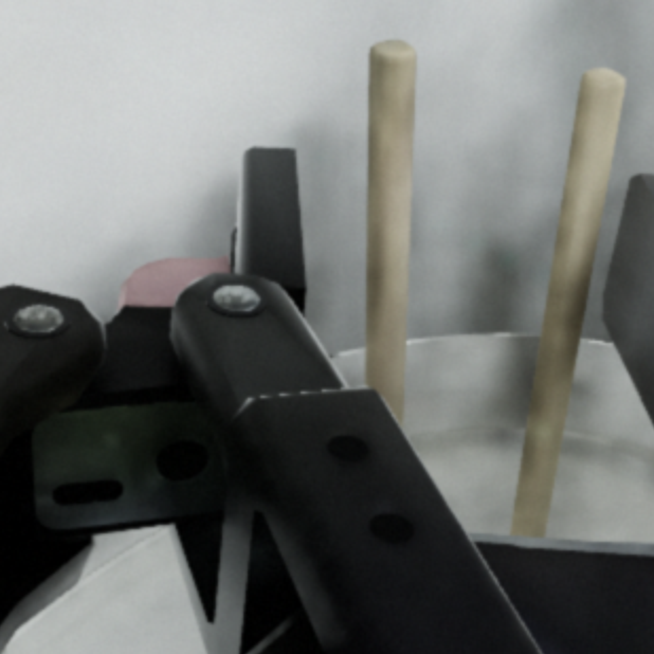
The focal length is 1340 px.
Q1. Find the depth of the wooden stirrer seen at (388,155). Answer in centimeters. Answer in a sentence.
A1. The estimated depth of the wooden stirrer seen at (388,155) from the camera is 15.3 centimeters.

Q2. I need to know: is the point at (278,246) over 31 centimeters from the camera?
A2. No.

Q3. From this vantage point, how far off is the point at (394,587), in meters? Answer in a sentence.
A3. The distance from the camera to the point at (394,587) is 0.088 meters.

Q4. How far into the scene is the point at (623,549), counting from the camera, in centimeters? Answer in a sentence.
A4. The distance from the camera to the point at (623,549) is 10.7 centimeters.

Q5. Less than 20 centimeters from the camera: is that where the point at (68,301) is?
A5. Yes.

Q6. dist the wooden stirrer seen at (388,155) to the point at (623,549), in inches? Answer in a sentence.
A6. Measured in 3D, the distance from the wooden stirrer seen at (388,155) to the point at (623,549) is 2.4 inches.

